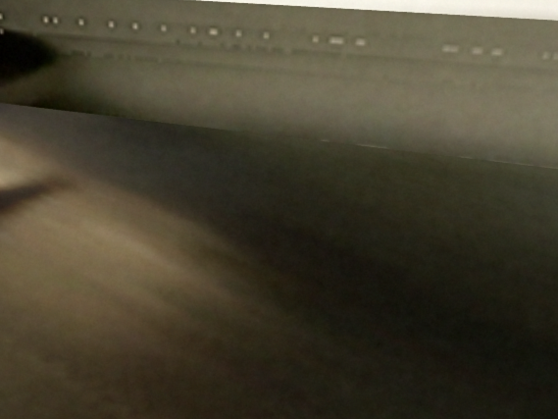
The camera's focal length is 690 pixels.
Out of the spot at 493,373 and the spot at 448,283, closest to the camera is the spot at 493,373.
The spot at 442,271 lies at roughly 37 cm from the camera.
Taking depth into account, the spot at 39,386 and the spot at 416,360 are 15 cm apart.
